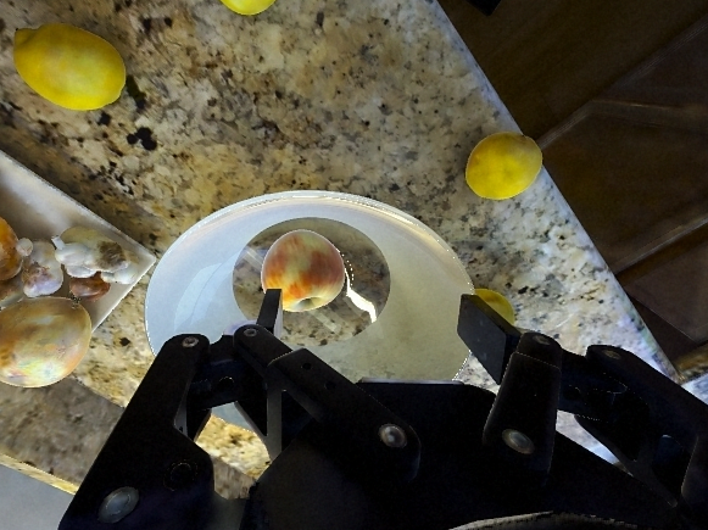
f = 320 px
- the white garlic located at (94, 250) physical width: 45 mm
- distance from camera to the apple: 280 mm
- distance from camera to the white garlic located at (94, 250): 307 mm
